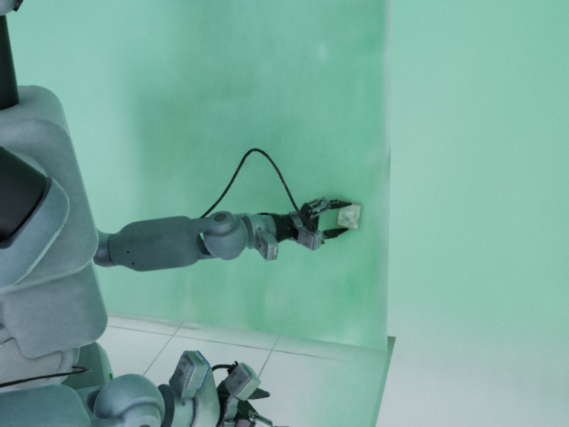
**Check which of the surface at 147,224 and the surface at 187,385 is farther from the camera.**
surface at 147,224

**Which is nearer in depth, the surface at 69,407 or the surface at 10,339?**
surface at 69,407

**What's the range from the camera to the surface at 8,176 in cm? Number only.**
61.3

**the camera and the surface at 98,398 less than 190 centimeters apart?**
yes

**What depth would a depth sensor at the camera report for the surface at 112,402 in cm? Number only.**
74.9

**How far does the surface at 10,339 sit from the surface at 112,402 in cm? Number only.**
21.2

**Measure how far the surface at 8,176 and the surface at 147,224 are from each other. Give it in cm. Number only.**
58.4

